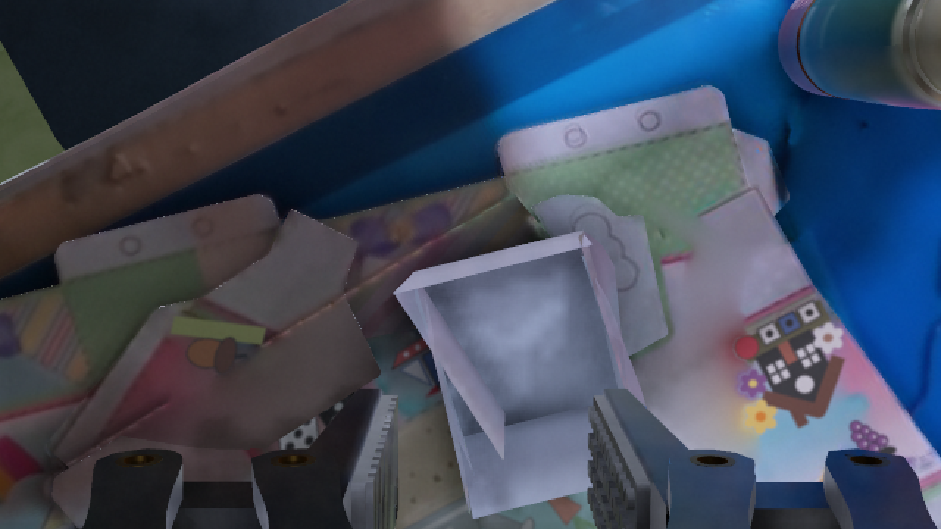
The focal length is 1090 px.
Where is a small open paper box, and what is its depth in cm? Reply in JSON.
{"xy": [557, 301], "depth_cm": 30.1}
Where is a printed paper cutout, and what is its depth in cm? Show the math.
Location: (274, 324)
Endpoints: (172, 304), (274, 442)
Size in pixels = √((274 - 172)² + (442 - 304)²) = 172 px
Physical size ≈ 4.9 cm
Distance from the camera = focal length × physical size / size in pixels = 1090 × 4.9 / 172 = 31.1 cm
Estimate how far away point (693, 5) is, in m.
0.298
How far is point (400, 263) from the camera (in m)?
0.306
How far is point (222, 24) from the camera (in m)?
1.085
